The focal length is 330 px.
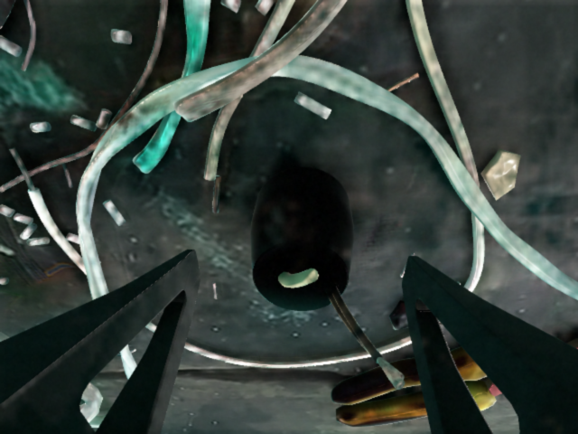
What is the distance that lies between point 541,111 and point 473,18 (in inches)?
1.68

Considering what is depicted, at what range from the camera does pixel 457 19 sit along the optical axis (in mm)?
102

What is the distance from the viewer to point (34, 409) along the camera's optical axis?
5.1 centimetres

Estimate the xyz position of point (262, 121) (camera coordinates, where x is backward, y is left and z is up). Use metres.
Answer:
(-0.123, 0.010, 0.036)

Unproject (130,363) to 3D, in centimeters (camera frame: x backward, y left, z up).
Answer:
(-17.6, 8.6, -7.9)

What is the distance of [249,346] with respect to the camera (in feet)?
0.66

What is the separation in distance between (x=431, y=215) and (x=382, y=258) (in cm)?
3.0

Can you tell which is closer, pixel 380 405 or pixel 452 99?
pixel 452 99

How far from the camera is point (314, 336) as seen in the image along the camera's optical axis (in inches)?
7.60

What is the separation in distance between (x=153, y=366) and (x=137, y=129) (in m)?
0.08

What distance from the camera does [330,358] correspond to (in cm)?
20.1

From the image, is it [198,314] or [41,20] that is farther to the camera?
[198,314]

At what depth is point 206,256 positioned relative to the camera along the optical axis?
6.40 inches

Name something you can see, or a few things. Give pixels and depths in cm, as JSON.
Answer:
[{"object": "long white cable", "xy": [190, 107], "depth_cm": 9.9}, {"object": "black cylindrical component", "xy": [321, 248], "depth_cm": 9.9}, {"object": "beige angular scrap", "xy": [504, 181], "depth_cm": 12.8}]

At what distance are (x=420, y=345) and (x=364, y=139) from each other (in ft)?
0.24

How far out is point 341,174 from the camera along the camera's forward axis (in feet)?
0.44

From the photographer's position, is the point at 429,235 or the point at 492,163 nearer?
the point at 492,163

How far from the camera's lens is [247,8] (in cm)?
10.3
